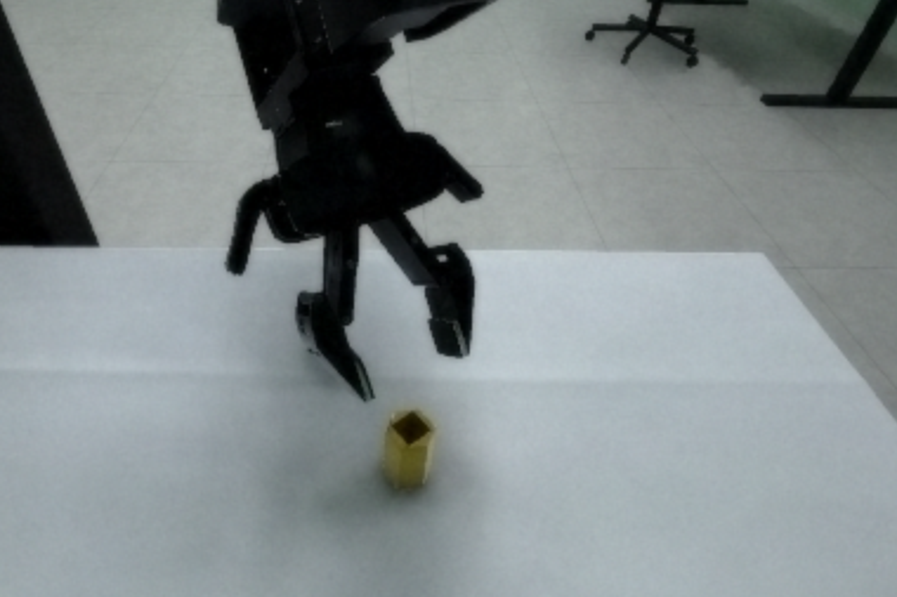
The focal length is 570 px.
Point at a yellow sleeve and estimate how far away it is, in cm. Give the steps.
Position in the image: (400, 463)
Endpoints: (406, 488), (412, 410)
Size in pixels = sqrt((412 - 406)**2 + (488 - 410)**2) = 78 px
Actual size ~ 4.8 cm
Depth = focal length * actual size / size in pixels = 570 * 4.8 / 78 = 35.1 cm
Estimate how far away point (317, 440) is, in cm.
36.8
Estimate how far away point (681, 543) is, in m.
0.326
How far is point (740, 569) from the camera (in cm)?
31.6
